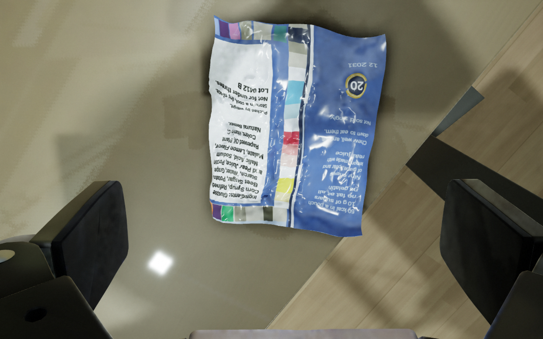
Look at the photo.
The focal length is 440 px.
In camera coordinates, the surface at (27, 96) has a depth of 17.3 cm.
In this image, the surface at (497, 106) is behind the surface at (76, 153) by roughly 90.5 cm.
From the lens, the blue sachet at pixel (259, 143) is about 16.5 cm away.
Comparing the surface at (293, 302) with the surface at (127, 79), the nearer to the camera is the surface at (127, 79).
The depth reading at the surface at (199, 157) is 18.0 cm.
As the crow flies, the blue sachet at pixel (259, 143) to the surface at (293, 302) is 113.9 cm.
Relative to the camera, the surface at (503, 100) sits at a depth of 108.1 cm.
